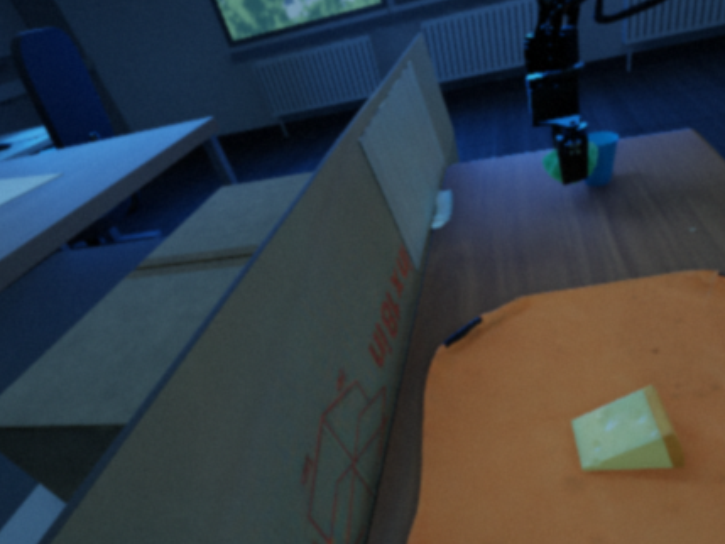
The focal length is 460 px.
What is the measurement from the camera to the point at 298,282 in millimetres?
280

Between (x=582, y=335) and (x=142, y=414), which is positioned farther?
(x=582, y=335)

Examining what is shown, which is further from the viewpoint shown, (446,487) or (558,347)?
(558,347)

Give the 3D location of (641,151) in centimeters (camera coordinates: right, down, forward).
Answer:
(36.9, -15.8, 57.8)

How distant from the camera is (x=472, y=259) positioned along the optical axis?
0.485 meters

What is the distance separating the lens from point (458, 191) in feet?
2.062

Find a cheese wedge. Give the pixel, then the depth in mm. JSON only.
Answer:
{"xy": [605, 446], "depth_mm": 254}

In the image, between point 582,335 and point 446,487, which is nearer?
point 446,487

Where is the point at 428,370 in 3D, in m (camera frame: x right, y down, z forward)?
(0.057, 0.082, 0.370)

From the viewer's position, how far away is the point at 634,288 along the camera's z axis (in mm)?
372

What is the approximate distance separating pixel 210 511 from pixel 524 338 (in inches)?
10.47

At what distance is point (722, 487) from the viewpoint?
0.226 metres

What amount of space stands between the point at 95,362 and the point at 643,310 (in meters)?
0.508

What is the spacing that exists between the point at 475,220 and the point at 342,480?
1.209 feet

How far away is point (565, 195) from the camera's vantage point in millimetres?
540

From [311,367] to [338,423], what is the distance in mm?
42

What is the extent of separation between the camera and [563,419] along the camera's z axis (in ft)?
0.956

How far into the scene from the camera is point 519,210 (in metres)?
0.541
